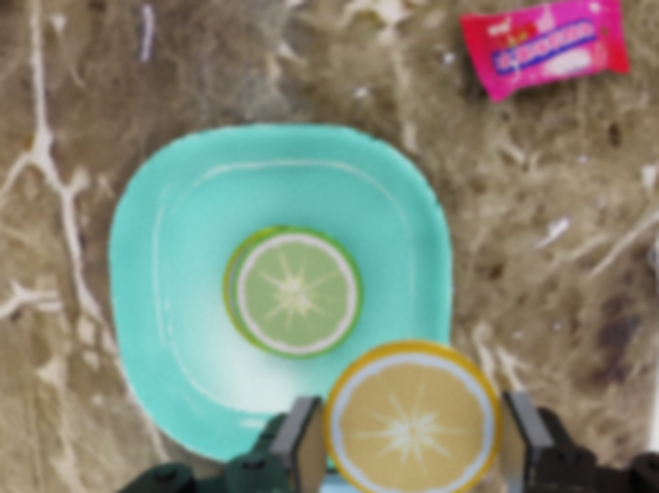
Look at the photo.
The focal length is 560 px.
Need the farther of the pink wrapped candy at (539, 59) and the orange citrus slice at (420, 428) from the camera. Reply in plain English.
The pink wrapped candy, it's more distant.
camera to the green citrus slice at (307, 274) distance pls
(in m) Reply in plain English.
Roughly 0.205 m.
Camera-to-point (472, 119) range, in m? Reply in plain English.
I'd say 0.208 m.
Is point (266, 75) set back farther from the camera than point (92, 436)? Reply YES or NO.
NO
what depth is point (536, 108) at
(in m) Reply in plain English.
The camera is 0.203 m from point (536, 108).
